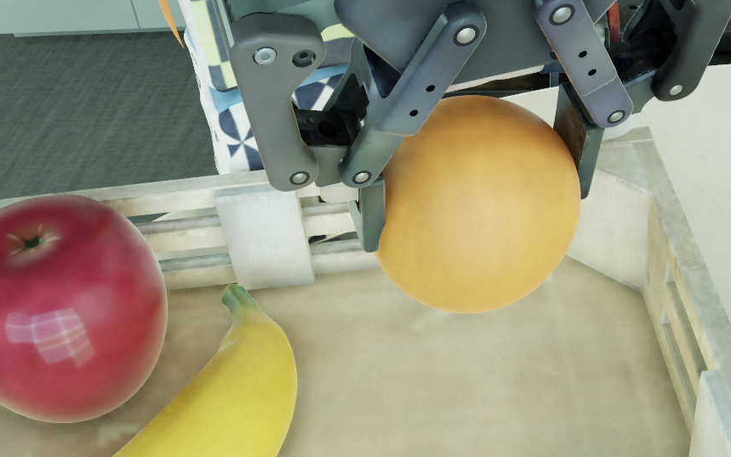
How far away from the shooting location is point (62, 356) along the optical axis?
318 mm

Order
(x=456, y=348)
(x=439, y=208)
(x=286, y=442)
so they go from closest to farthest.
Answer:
(x=439, y=208)
(x=286, y=442)
(x=456, y=348)

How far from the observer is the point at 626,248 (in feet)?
1.22

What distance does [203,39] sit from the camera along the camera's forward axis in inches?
14.15

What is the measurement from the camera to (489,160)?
294 millimetres

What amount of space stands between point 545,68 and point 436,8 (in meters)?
0.36

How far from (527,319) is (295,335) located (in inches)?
3.52

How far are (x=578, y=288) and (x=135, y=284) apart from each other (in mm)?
168

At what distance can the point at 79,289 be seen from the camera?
31.7 cm

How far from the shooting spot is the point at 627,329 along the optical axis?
36.5 centimetres

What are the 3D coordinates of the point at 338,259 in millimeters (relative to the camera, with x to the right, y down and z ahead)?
(-11, 13, 405)

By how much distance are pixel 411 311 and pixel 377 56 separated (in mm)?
136

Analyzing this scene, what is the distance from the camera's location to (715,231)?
40.8cm

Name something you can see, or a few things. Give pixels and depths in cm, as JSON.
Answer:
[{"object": "red apple", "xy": [71, 290], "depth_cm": 31.6}, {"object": "orange fruit", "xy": [451, 202], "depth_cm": 29.4}]

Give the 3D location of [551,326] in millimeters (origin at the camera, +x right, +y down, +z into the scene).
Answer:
(70, 37, 370)

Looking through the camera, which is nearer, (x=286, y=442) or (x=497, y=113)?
(x=497, y=113)

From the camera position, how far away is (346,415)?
0.35 meters

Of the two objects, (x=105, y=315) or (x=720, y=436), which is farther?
(x=105, y=315)
